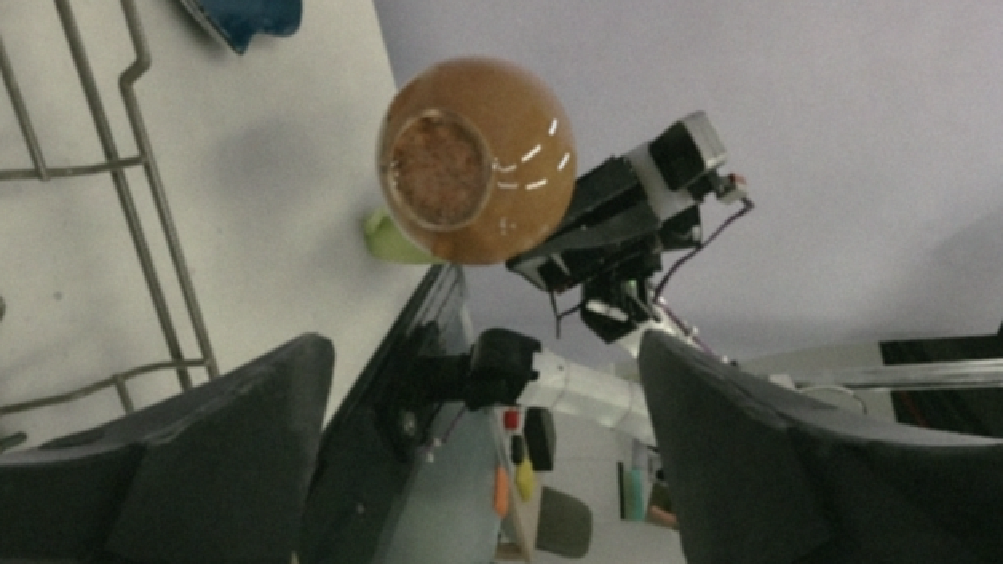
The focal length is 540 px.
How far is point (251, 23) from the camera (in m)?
0.438
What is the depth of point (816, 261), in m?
0.836
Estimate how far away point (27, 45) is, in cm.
28.3
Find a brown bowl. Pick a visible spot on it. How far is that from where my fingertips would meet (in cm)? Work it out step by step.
Where the fingertips would meet: pixel (480, 325), depth ≈ 14.5 cm
Brown bowl: pixel (460, 120), depth ≈ 28.6 cm
Ahead = object depth − fingertip depth = 28.6 − 14.5 = 14.1 cm
Right of the fingertips ≈ -1.4 cm
Down from the fingertips ≈ -11.3 cm
Straight-line distance = √(ahead² + right² + down²) = √(14.1² + (-1.4)² + (-11.3)²) = 18.1 cm
